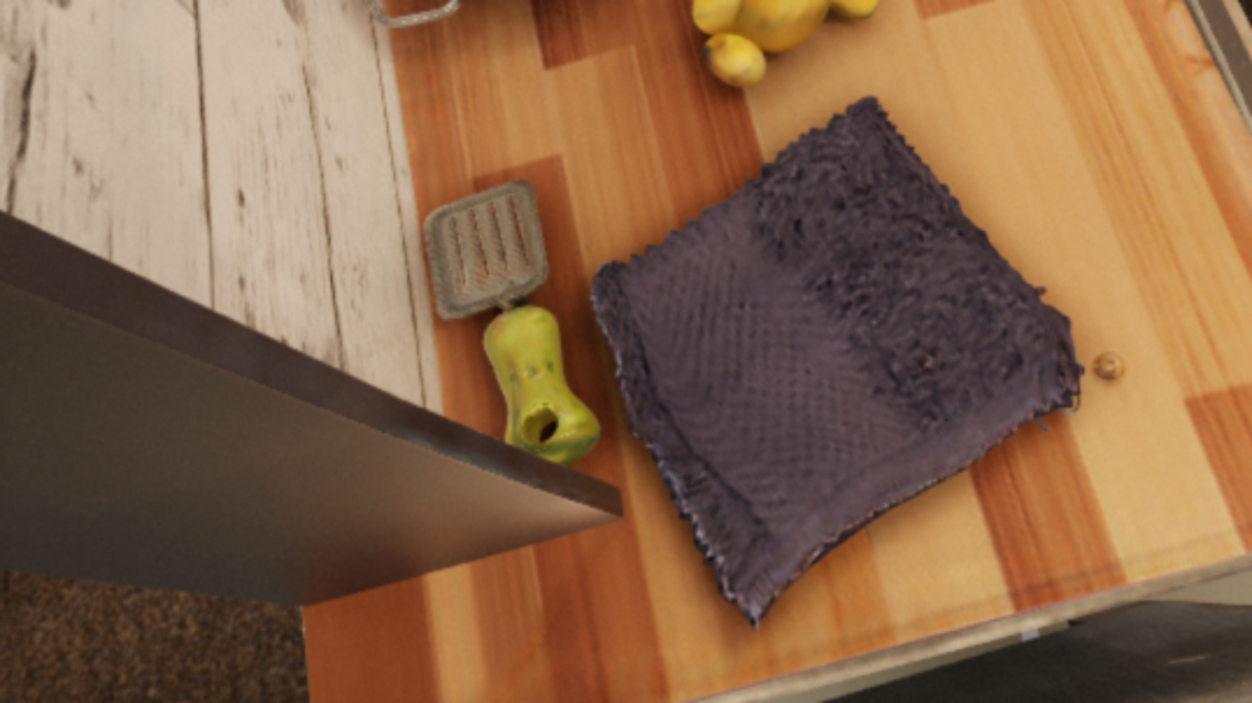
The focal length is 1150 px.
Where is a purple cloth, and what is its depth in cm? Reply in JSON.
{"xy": [801, 336], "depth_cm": 31.8}
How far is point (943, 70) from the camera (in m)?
0.349
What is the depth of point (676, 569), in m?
0.304
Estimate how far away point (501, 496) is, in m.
0.247
